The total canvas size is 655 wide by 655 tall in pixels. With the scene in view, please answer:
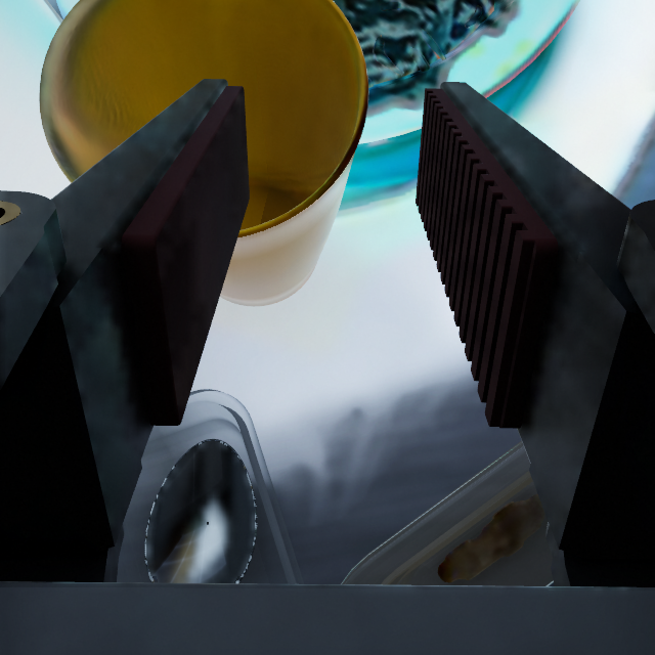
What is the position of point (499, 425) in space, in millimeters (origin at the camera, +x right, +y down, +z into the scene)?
(18, 10, 68)

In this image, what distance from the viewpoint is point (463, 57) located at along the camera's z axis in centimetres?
25.5

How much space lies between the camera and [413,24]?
0.259 meters

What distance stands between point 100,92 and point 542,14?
0.175m

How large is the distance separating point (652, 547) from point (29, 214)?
56 millimetres

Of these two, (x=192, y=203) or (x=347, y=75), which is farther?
(x=347, y=75)

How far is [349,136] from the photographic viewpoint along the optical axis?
0.171 metres

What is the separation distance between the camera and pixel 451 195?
0.090 meters

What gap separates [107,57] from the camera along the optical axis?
0.169 m

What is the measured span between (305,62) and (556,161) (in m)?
0.124

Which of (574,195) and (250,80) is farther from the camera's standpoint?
(250,80)

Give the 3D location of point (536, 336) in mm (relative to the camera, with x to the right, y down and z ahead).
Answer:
(20, 1, 61)

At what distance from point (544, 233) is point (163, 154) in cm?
4.4

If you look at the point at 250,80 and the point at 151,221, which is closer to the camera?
the point at 151,221

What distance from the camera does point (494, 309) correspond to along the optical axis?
6.6 cm

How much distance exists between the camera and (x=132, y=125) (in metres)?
0.192

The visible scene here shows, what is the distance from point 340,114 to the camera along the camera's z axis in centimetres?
17.9
